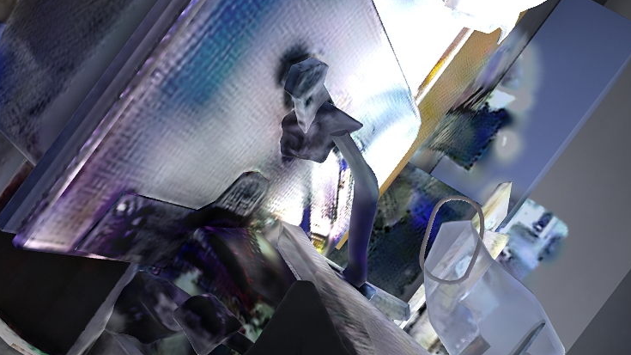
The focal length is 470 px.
### What's the z-distance of the spot at pixel (393, 177) from the camera?
About 158.7 centimeters

### Depth estimate for the translucent curved sheet at (494, 309), please.
About 43.8 centimeters

### From where this photo was taken, how far away is the spot at pixel (57, 211)?
About 12.7 centimeters

### How far back from the lens is the spot at pixel (201, 291)?
About 17.1 centimeters

